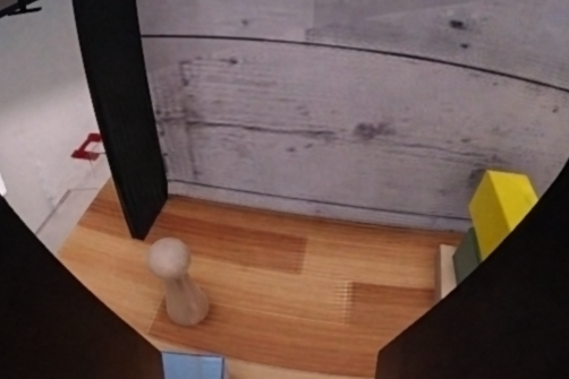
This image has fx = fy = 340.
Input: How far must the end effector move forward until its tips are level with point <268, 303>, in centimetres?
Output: That'd be 11.3 centimetres.
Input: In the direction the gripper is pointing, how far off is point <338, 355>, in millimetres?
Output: 88 millimetres from the fingertips.
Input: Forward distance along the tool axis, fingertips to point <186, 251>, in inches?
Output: 2.9 inches ahead.
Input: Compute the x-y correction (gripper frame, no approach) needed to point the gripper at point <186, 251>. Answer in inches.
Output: Go 1.4 inches left and 0.5 inches up.
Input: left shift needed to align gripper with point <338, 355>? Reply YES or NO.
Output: NO
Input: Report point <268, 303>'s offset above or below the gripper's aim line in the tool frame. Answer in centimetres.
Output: Move the gripper 2.6 centimetres down.
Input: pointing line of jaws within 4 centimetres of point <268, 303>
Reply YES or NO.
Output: YES
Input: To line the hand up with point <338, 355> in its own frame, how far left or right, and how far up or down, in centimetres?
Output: Move 3.7 centimetres right and 4.8 centimetres down.
